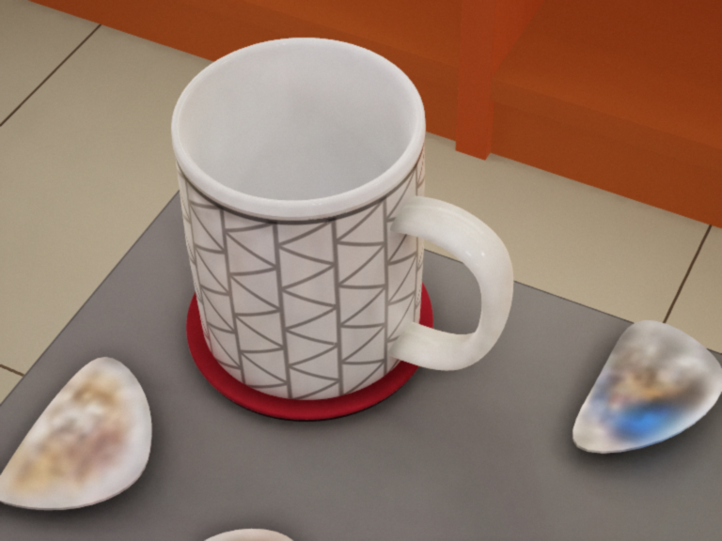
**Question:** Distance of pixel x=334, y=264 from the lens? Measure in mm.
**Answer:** Approx. 437 mm.

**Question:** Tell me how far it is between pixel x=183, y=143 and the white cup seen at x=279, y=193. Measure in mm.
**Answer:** Approx. 82 mm.

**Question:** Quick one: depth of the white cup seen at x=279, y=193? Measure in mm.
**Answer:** Approx. 514 mm.

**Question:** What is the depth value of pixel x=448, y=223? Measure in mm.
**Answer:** Approx. 432 mm.

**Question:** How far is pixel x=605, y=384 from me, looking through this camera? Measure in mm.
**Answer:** Approx. 485 mm.

